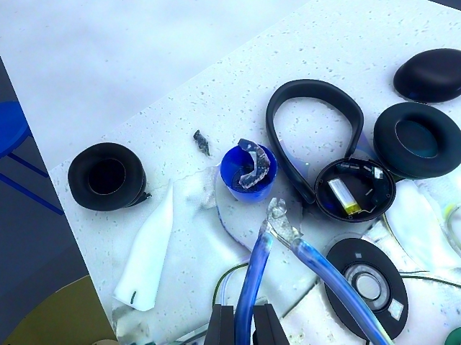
- How far in the gripper's pointing direction does the white flat tapered slab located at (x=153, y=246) lie beyond the fingertips (inches)?
= 5.3
- I'm teleoperating. How do I nudge the gripper in its own frame to get to the black headphones located at (x=370, y=184) (inches)? Count right and down and forward as positive.
= [6.4, -3.1, 5.2]
- How much should the end effector move right or left, up or down, and forward or back to get to the dark earcup located at (x=402, y=139) (inches)? Positive means right and down and forward.
= [7.8, -5.2, 5.1]
